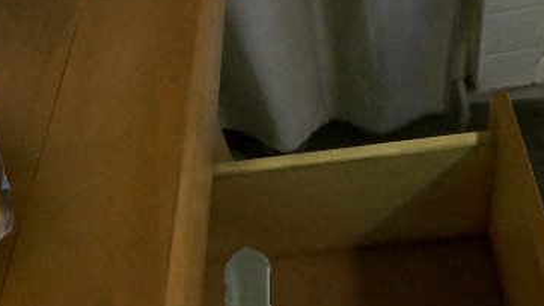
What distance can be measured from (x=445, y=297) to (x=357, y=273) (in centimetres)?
7.1

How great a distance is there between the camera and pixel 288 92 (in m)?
1.26

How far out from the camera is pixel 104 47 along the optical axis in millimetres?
392

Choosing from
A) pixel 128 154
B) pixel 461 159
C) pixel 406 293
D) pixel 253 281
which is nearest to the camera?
pixel 253 281

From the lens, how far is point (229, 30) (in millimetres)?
1092

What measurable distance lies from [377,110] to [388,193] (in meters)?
0.85

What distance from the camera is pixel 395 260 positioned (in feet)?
1.77

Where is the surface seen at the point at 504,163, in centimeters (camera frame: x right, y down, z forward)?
(15.4, 0.7, 44.1)

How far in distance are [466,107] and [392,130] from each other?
16.5cm

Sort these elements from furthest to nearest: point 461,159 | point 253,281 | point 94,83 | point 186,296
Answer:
1. point 461,159
2. point 94,83
3. point 186,296
4. point 253,281

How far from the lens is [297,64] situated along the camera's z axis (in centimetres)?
125.3

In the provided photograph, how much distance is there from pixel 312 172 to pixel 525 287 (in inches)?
6.26

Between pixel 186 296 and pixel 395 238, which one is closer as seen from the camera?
pixel 186 296

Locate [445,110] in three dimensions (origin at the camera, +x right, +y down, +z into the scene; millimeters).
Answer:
(362, -88, 1385)

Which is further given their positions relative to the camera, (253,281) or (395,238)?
(395,238)

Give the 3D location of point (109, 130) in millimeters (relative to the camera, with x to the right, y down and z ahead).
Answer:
(-87, -12, 347)

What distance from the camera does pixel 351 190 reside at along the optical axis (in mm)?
492

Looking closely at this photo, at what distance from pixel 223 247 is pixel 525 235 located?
251mm

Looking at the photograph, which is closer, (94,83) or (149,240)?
(149,240)

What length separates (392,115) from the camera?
1.35 meters

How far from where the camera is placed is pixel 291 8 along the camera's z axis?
1163 millimetres

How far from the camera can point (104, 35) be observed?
15.74 inches

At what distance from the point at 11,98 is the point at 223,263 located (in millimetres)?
257
